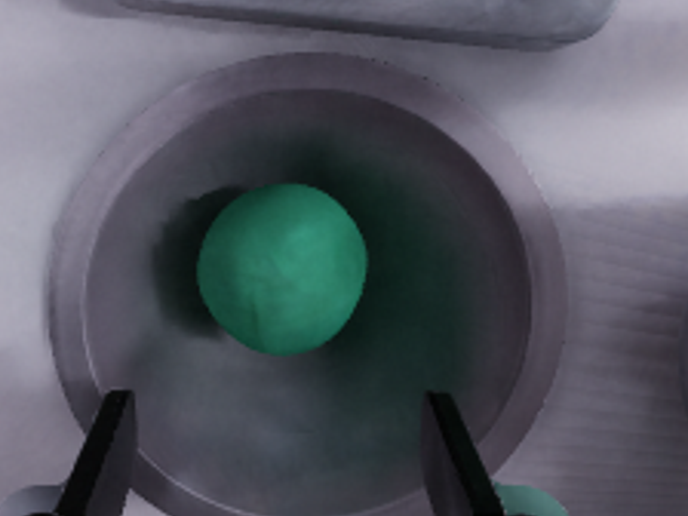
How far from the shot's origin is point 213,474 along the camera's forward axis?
0.676 ft

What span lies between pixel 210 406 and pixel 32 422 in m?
0.066

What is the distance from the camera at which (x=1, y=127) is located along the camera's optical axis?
0.530 ft

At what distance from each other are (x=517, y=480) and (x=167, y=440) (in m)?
0.119

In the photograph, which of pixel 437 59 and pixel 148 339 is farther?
pixel 148 339

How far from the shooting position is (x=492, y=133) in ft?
0.580

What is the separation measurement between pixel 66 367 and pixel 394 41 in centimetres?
14.8

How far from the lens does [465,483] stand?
0.397 feet

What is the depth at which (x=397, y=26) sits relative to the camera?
15.5 cm

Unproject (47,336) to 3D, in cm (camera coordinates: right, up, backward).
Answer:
(-9.9, -2.6, -17.9)

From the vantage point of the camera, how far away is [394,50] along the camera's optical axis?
0.170 m

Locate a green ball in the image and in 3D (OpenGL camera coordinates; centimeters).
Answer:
(302, 256), at (-1.5, 0.1, -18.5)

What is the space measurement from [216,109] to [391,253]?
10.7 cm

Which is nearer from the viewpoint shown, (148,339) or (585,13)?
(585,13)

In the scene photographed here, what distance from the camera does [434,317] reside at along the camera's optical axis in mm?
236

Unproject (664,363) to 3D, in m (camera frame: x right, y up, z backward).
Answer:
(0.101, -0.032, -0.203)

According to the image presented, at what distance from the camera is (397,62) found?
171mm
